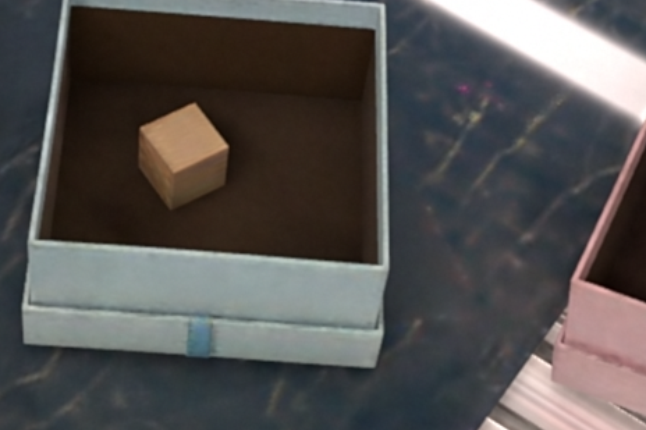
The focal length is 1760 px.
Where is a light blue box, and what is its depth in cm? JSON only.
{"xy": [248, 50], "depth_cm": 82.9}
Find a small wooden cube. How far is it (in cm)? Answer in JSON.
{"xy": [191, 167], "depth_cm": 78.7}
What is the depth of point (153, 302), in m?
0.735
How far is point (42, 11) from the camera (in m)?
0.886
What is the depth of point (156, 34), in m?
0.821
